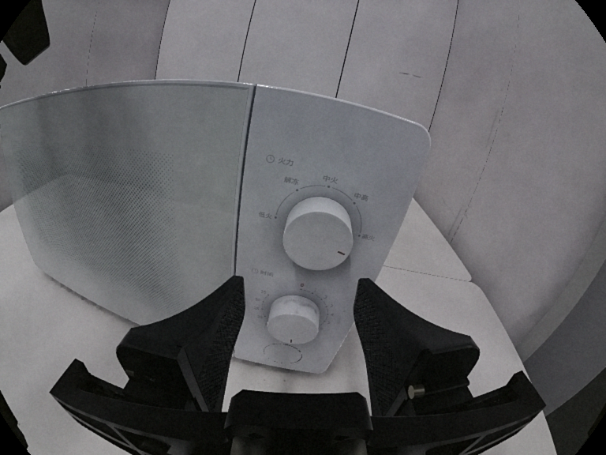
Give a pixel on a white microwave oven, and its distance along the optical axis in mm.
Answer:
(161,240), 156 mm

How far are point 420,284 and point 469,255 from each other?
0.22 metres

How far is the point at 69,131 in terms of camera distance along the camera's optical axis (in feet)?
0.38

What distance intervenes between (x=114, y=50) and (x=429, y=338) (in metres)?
1.06

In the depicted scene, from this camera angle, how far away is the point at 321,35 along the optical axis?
0.74 m

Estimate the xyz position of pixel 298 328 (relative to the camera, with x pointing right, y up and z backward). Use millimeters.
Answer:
(-3, -70, -160)

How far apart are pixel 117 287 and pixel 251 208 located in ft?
0.59

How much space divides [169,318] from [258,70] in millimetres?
1009

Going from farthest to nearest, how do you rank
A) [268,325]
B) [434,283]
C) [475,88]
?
1. [475,88]
2. [434,283]
3. [268,325]

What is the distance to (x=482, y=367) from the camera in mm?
258

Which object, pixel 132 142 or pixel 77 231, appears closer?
pixel 132 142

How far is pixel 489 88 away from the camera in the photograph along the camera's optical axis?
464 mm

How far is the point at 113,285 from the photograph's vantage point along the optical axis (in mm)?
191

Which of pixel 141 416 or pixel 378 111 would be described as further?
pixel 378 111

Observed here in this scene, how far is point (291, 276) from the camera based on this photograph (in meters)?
0.16

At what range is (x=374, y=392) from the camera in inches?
3.14

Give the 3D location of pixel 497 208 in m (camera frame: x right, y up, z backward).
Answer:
(0.448, 0.043, -0.438)

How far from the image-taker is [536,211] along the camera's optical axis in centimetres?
31.9
